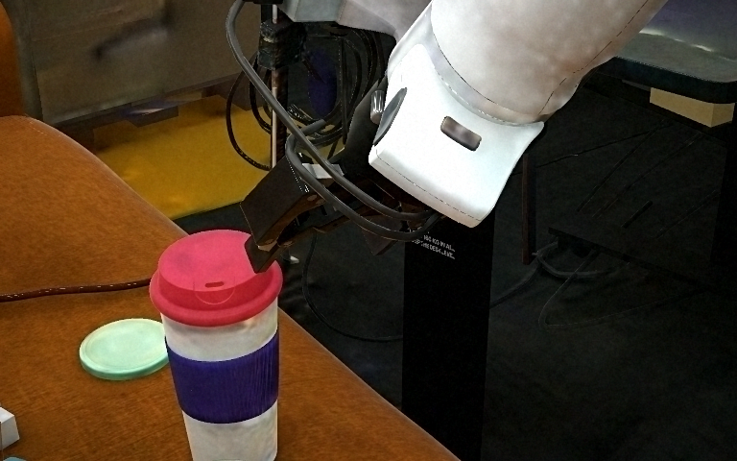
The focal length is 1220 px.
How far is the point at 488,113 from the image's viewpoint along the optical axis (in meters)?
0.607

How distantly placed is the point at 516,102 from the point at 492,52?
3.0 centimetres

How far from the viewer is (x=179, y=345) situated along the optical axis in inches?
34.49

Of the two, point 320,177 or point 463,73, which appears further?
point 320,177

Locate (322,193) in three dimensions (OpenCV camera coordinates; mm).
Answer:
(-22, -18, 589)

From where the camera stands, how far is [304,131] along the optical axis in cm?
60.9

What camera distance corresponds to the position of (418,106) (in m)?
0.597

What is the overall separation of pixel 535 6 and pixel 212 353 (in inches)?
16.27

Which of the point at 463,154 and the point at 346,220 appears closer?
the point at 463,154

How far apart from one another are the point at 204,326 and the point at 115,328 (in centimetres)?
28.2

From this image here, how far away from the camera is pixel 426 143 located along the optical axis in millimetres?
592

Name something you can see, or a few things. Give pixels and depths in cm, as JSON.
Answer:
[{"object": "light green disc", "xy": [107, 359], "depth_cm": 106.5}, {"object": "pink lid", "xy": [186, 292], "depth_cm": 84.9}, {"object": "dark brown lamp cord", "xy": [64, 291], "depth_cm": 115.1}]

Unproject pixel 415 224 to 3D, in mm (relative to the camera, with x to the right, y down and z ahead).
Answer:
(30, -4, 772)

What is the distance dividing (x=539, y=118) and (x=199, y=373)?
0.371 meters

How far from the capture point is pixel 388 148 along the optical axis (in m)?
0.586

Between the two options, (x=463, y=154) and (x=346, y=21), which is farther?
(x=346, y=21)

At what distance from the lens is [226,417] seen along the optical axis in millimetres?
902

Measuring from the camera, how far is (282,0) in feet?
2.130
